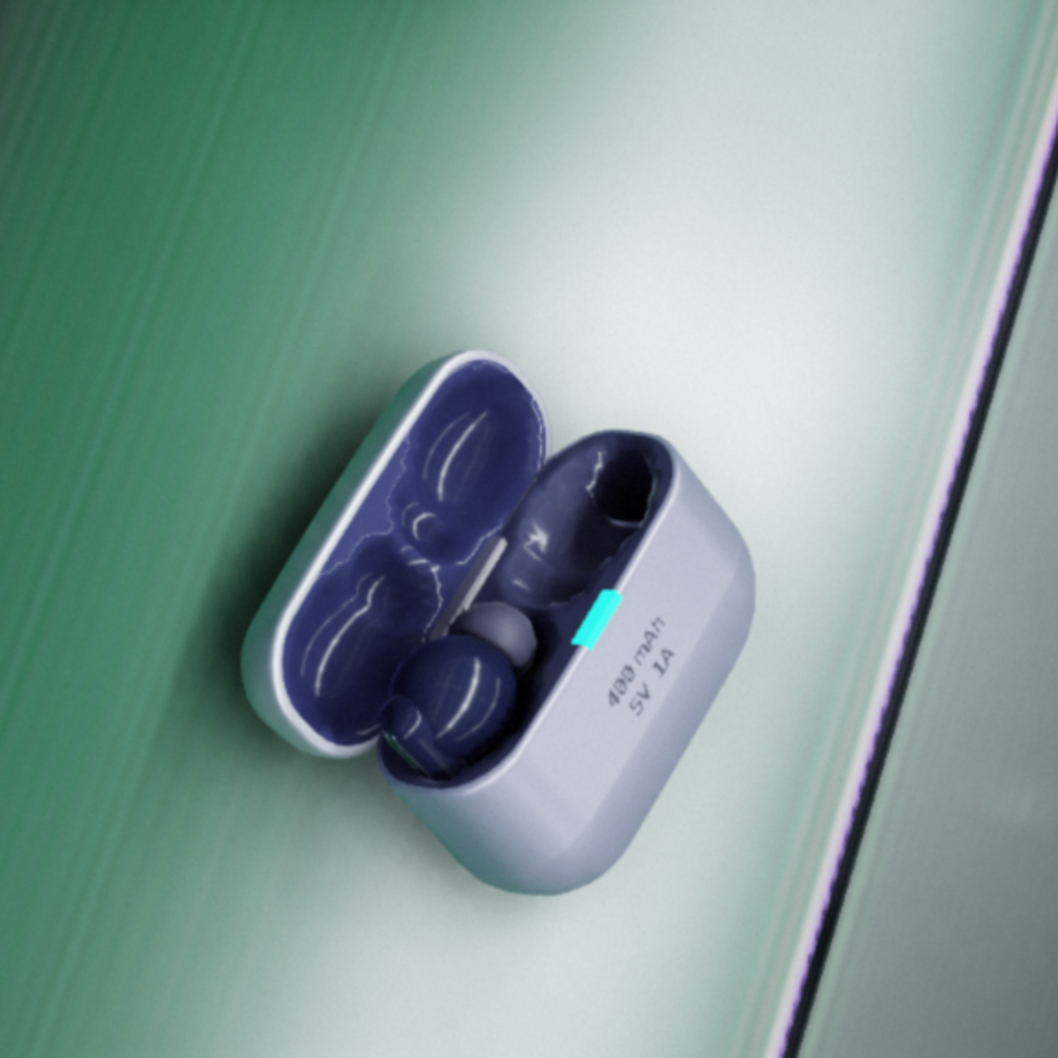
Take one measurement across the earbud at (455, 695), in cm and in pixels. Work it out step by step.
Actual size ≈ 2.4 cm
Endpoints: (399, 752), (530, 621)
Size in the image = √((530 - 399)² + (752 - 621)²) = 185 px
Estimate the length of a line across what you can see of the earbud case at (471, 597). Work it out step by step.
Actual size ≈ 5.6 cm
Endpoints: (323, 505), (694, 735)
Size in the image = √((694 - 323)² + (735 - 505)²) = 437 px
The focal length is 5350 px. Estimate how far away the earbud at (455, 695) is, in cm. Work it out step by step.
Depth = focal length × actual size / size in the image = 5350 × 2.4 / 185 = 69.4 cm
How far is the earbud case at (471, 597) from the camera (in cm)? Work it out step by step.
Depth = focal length × actual size / size in the image = 5350 × 5.6 / 437 = 68.6 cm
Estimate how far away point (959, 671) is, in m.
0.717
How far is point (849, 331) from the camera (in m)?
0.729
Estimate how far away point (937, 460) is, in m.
0.729
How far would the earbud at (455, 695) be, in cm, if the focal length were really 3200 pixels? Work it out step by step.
Depth = focal length × actual size / size in the image = 3200 × 2.4 / 185 = 41.5 cm
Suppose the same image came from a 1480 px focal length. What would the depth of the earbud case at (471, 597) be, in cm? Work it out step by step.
Depth = focal length × actual size / size in the image = 1480 × 5.6 / 437 = 19.0 cm
